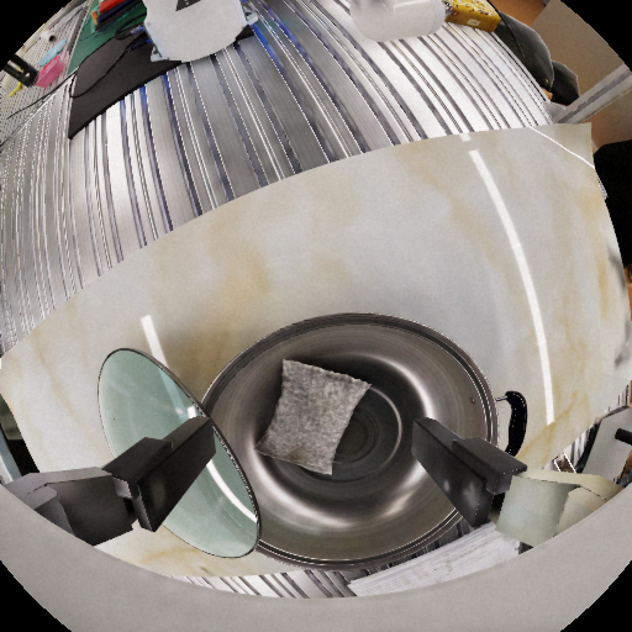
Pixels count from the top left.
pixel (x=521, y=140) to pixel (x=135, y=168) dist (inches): 21.1
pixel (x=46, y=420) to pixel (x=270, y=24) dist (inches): 29.9
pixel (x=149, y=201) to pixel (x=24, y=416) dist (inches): 19.5
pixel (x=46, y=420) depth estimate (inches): 11.3
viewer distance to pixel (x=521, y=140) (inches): 10.2
